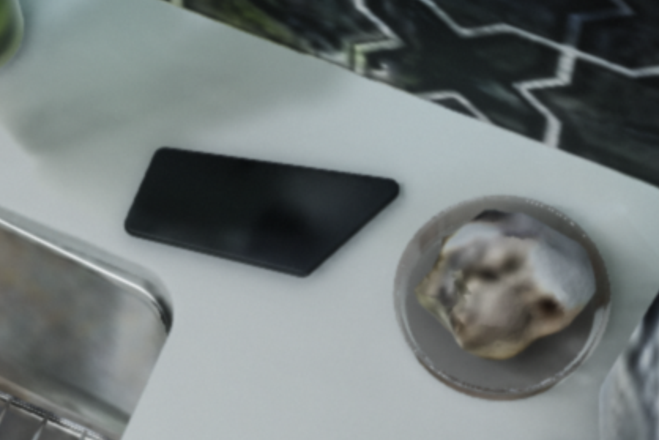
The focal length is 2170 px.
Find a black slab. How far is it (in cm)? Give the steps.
Location: (242, 204)
Opposite edges: (134, 197), (360, 230)
Size in pixels = √((360 − 134)² + (230 − 197)²) = 228 px
Actual size ≈ 11.9 cm
Distance = focal length × actual size / size in pixels = 2170 × 11.9 / 228 = 113.3 cm
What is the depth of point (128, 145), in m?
1.154
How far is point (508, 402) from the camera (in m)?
1.084
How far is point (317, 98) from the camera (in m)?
1.157
